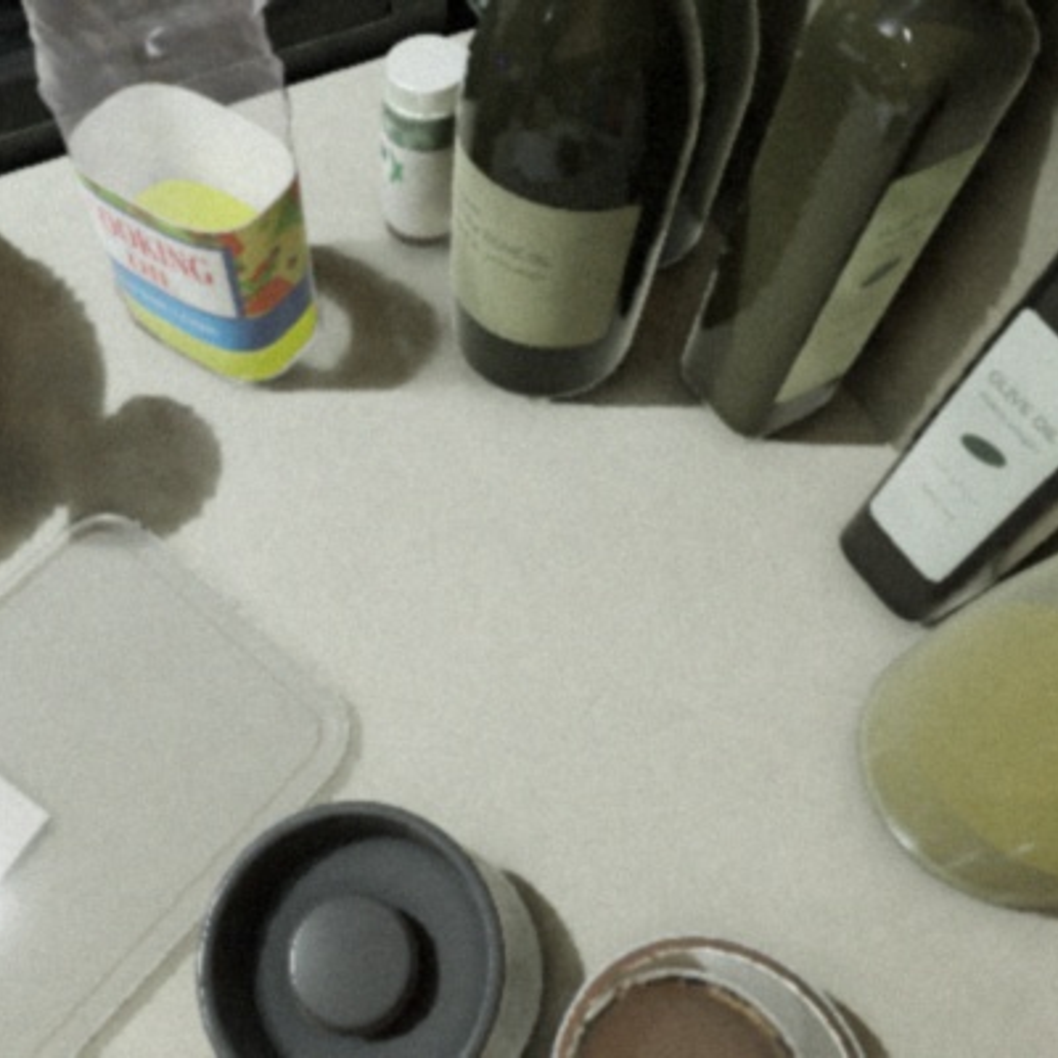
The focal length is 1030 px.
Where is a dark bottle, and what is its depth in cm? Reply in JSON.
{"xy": [607, 72], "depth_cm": 35.7}
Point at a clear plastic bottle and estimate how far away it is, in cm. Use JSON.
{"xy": [160, 70], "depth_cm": 36.5}
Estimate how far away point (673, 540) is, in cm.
48.2
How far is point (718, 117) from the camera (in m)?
0.470
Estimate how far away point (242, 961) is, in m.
0.359
